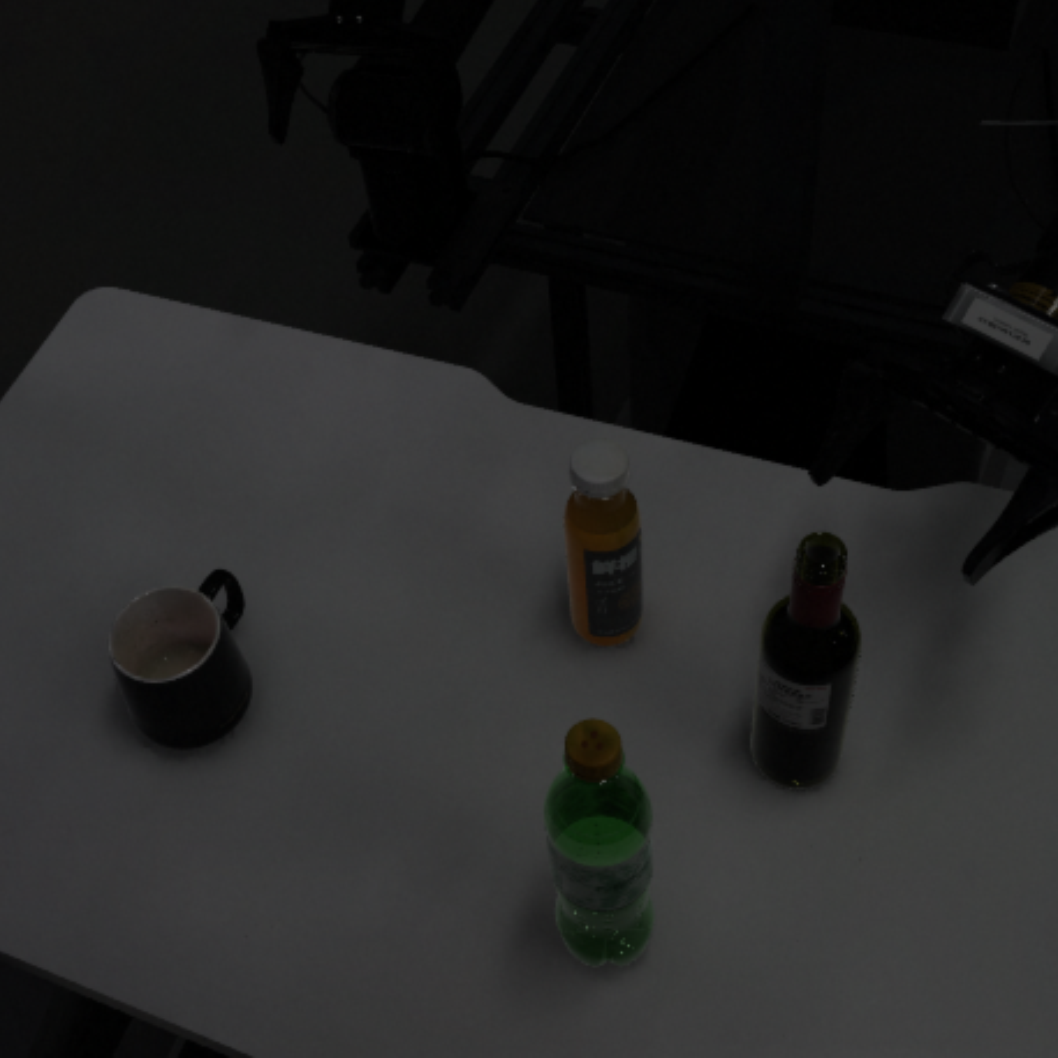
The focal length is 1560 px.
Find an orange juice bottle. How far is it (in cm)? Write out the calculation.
Pixel: (605, 596)
Endpoints: (567, 563), (640, 557)
Span in pixels = √((640 − 567)² + (563 − 557)²) = 73 px
Real span ≈ 5.0 cm
Distance from the camera = focal length × real span / span in pixels = 1560 × 5.0 / 73 = 106.8 cm
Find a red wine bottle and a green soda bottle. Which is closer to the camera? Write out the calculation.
Red wine bottle: pixel (792, 758), depth ≈ 102.4 cm
Green soda bottle: pixel (591, 899), depth ≈ 91.2 cm
Comparison: 91.2 < 102.4
Closer: green soda bottle
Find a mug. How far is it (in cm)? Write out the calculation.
Pixel: (163, 649)
Endpoints: (164, 586), (212, 742)
Span in pixels = √((212 − 164)² + (742 − 586)²) = 163 px
Real span ≈ 11.9 cm
Distance from the camera = focal length × real span / span in pixels = 1560 × 11.9 / 163 = 113.9 cm
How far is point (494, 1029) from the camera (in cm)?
98.9
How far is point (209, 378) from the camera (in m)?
1.382
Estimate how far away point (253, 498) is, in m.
1.289
